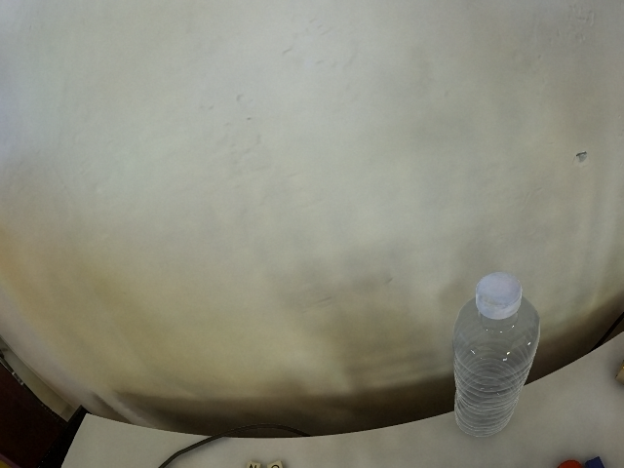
* **point [399, 183] distance from viewpoint:** 18.6 centimetres
* **point [399, 183]–the dark cord at [203, 442] distance:** 40.1 centimetres
* **spatial distance the clear water bottle at [511, 339] to point [211, 404]:** 47.1 centimetres
* **the dark cord at [203, 442] camera range:** 30.3 centimetres
* **the clear water bottle at [511, 339] z-depth:** 13.2 centimetres
* **camera range to point [308, 117]:** 17.0 centimetres
* **true distance point [615, 217] to point [308, 117]:** 30.7 centimetres
